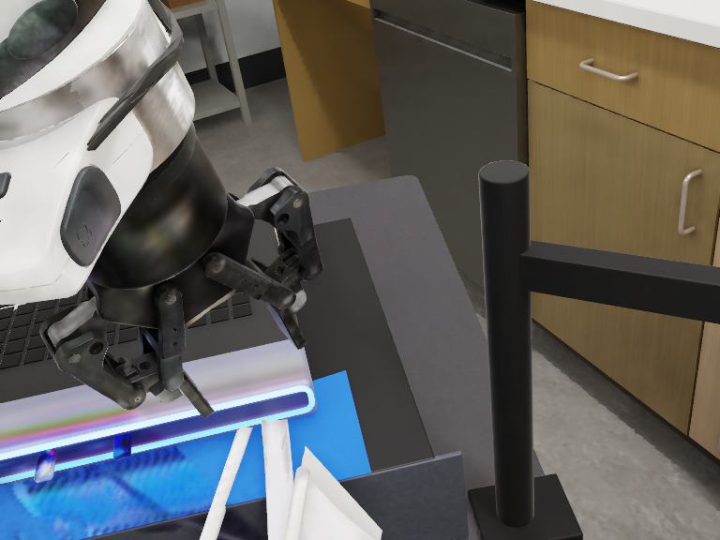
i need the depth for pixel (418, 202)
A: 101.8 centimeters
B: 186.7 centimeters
A: 101.8 centimeters
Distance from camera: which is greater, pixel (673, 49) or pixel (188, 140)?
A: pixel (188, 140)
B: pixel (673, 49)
B: pixel (673, 49)
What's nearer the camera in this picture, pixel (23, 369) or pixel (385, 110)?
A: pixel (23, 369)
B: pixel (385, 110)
A: pixel (23, 369)
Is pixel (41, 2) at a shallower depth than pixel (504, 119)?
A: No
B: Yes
B: Yes
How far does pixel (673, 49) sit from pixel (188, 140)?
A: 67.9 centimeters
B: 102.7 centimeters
B: 102.7 centimeters
